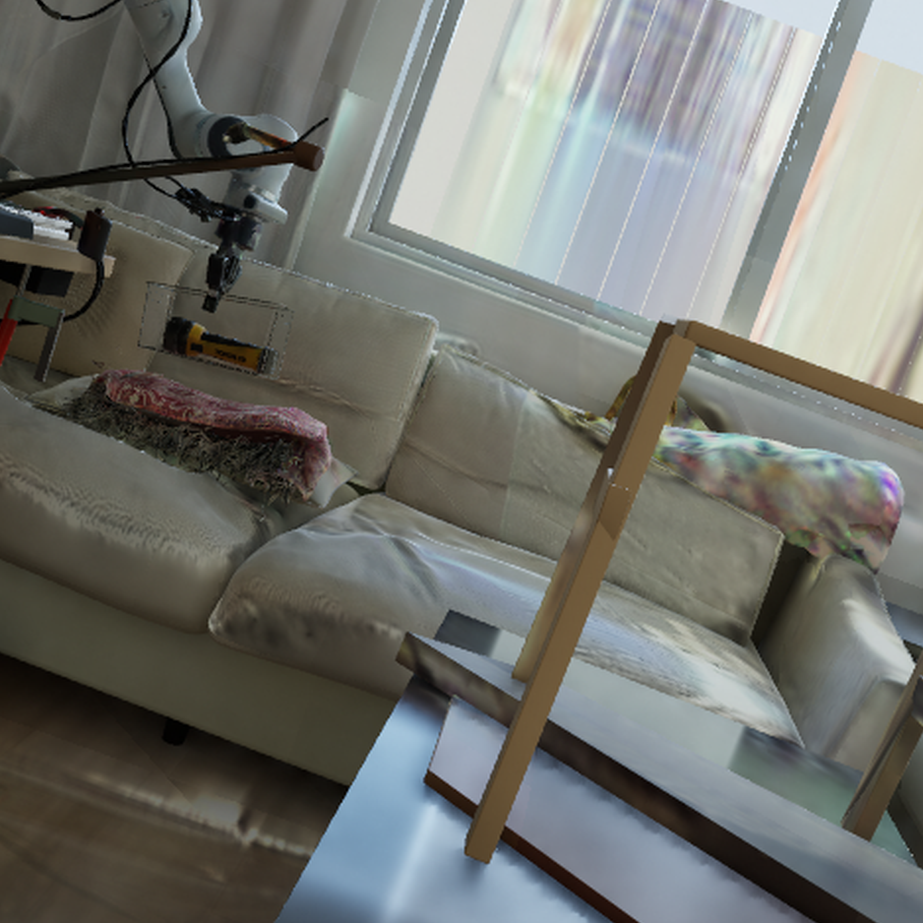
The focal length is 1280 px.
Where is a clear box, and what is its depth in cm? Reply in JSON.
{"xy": [254, 333], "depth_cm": 223.5}
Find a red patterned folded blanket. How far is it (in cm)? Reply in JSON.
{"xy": [233, 430], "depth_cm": 221.5}
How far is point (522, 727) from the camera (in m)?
1.02
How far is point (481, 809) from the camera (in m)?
1.01
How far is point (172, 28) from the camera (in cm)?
205.4
